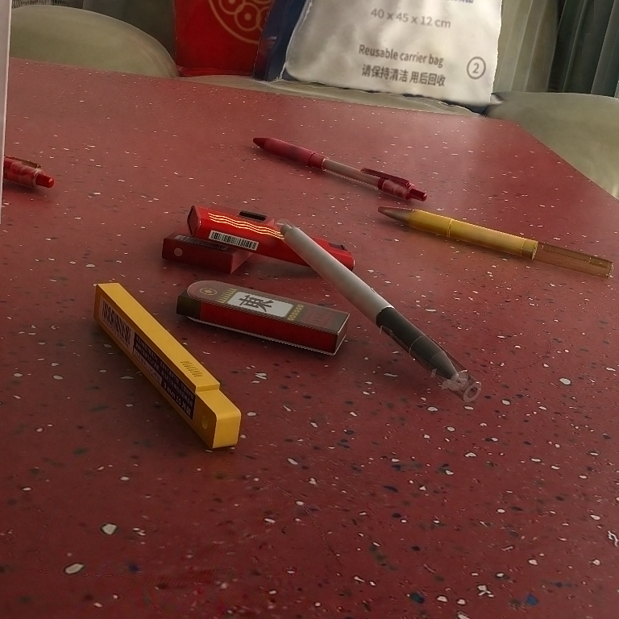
Q1. How far back from the lens is the long yellow case in inches? A rough figure will do.
A1. Roughly 14 in.

Q2. The flat patterned box located at (204, 302) length in inches? A rough figure will do.
A2. Roughly 3 in.

Q3. Estimate the camera's range to the red pen located at (18, 176). Use inches. A rough figure will do.
A3. Roughly 20 in.

Q4. Checking: how far is the flat patterned box located at (204, 302) from my camera right now in inches? A rough figure will do.
A4. Roughly 15 in.

Q5. If I'm looking through this camera, how far away is the slim red lighter located at (275, 248) in inches? A rough figure will do.
A5. Roughly 18 in.

